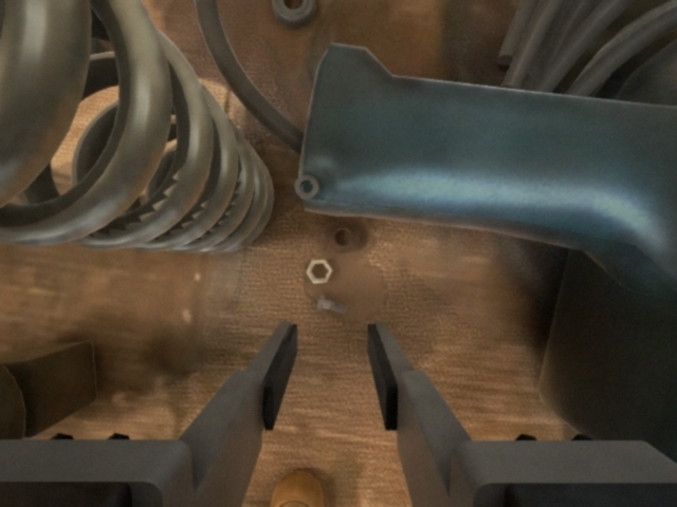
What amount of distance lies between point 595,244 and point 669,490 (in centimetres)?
9.1

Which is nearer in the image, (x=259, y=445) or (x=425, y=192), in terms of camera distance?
(x=259, y=445)

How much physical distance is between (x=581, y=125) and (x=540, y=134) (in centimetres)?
1.4

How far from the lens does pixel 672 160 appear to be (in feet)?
0.28

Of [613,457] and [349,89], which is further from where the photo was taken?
[349,89]

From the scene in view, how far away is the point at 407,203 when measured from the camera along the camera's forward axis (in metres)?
0.09

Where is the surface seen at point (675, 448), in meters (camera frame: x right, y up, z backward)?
(0.108, -0.063, -0.088)

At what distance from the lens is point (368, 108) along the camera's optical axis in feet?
0.29

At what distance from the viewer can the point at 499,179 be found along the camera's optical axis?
87 millimetres

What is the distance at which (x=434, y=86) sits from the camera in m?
0.09

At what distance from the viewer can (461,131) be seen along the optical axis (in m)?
0.09

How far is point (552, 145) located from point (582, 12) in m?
0.10

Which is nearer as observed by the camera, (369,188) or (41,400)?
(369,188)

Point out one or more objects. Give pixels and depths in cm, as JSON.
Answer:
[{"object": "small grey ring", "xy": [287, 20], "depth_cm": 15.2}, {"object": "grey cord", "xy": [227, 69], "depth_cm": 10.1}]

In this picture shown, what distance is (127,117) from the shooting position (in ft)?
0.17

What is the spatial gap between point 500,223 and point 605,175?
0.107 ft

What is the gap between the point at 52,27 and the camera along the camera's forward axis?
1.36 inches

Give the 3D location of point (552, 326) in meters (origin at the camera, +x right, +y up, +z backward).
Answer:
(0.113, -0.039, -0.144)
